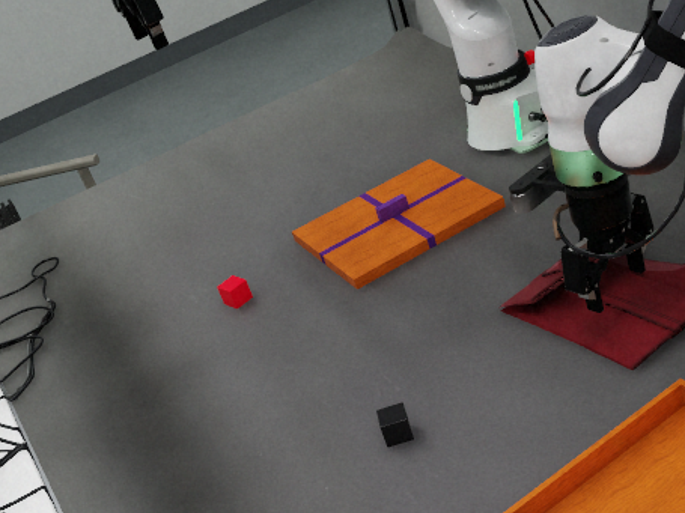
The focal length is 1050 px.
What's the z-distance of pixel column 103, row 504 from the camera? Reply in plain English.
Pixel column 103, row 504 sits about 1.42m away.
i need the depth for the black cube near column 392, row 423
Reply in plain English.
Around 1.33m.
From where this photo was taken, how far away is pixel column 428, row 5? Reply in plain English.
2.49m from the camera.
How far is the lid near column 378, row 244 from me, looking through this camera? Reply in plain English.
Looks like 1.75m.
Work out how far pixel column 157, row 167 is from the camera's viewpoint. Reply in plain English.
Pixel column 157, row 167 sits about 2.35m away.
Now determine: pixel column 124, row 283 or pixel column 532, row 274, which is farther from the camera? Reply in plain English.
Pixel column 124, row 283, by depth.
